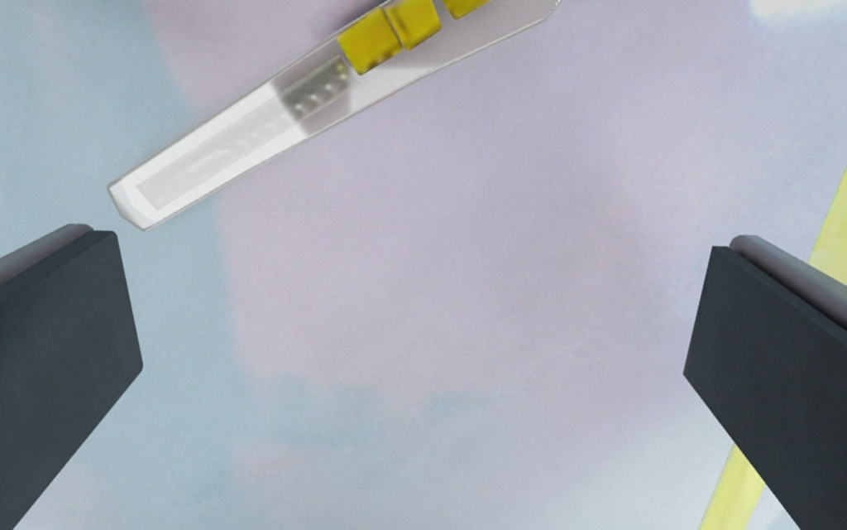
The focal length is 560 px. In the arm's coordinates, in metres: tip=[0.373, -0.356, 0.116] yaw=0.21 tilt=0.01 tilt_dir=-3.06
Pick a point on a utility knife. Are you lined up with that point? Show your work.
Utility knife: pixel (324, 101)
Spot straight below the gripper: (420, 163)
Error right in the picture ≈ -0.025 m
Error up in the picture ≈ 0.018 m
Picture right, in the arm's axes = (cos(yaw), sin(yaw)) = (cos(0.21), sin(0.21)) = (0.978, 0.208)
Picture up, in the arm's axes = (-sin(yaw), cos(yaw)) = (-0.208, 0.978)
Move = error right · picture right + error up · picture up = -0.025 · (0.978, 0.208) + 0.018 · (-0.208, 0.978) = (-0.028, 0.012) m
Goal = tip + move = (0.373, -0.356) + (-0.028, 0.012) = (0.345, -0.344) m
Distance to move = √((-0.028)² + 0.012²) = 0.030 m
Lined up (within 0.02 m)? 0.030 ≥ 0.02, so no
